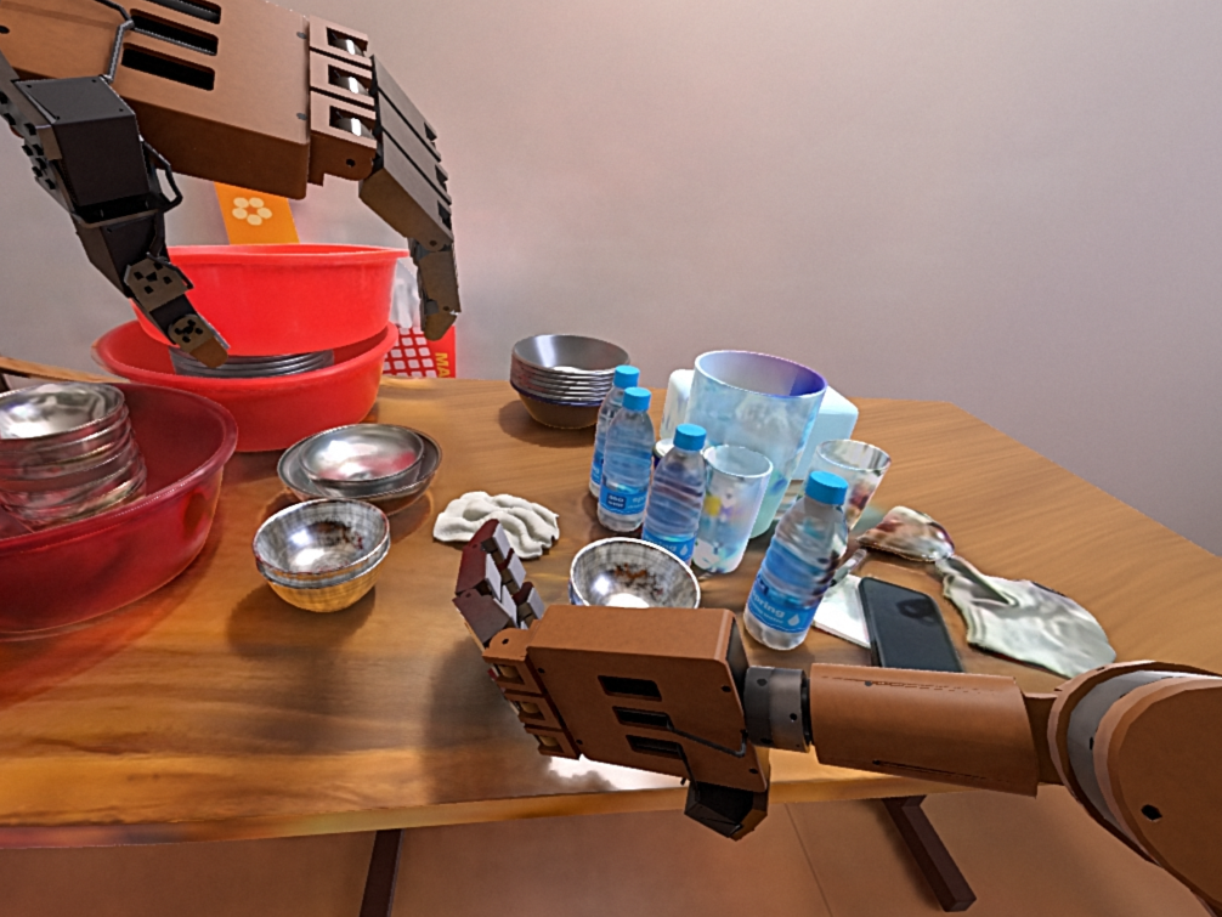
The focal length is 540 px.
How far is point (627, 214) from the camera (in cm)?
132.3
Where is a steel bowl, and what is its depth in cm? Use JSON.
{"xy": [306, 555], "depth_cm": 54.7}
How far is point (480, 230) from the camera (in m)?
1.313
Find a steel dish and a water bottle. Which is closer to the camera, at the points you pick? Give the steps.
Steel dish: pixel (564, 349), depth: about 99.4 cm
Water bottle: pixel (629, 429), depth: about 61.6 cm
Comparison: 61.6 < 99.4
Closer to the camera: water bottle
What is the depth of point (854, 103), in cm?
124.6
